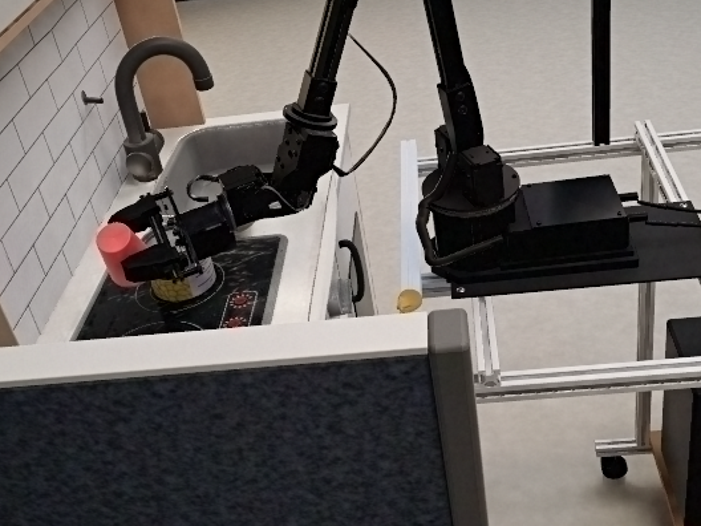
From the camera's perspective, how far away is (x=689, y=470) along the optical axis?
4.065 feet

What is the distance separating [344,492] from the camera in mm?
458

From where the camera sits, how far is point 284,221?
40.16 inches

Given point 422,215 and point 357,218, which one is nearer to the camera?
point 422,215

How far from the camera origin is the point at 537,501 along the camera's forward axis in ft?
4.924

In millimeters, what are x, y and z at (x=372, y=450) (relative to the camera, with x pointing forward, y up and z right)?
(437, -89, 11)

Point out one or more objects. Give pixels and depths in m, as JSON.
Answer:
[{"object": "red cup", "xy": [109, 239], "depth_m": 0.804}]

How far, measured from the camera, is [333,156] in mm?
815

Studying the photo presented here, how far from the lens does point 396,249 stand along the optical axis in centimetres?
218.5

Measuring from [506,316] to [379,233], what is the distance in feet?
1.539

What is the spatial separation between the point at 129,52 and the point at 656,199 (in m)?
0.698

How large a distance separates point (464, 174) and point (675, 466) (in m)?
0.692

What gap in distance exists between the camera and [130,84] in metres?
1.080

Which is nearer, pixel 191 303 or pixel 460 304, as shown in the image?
pixel 191 303

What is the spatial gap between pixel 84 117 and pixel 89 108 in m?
0.022

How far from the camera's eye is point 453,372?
0.400 m

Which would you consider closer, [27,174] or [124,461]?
[124,461]

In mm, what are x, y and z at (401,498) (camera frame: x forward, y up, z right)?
(459, -117, 26)
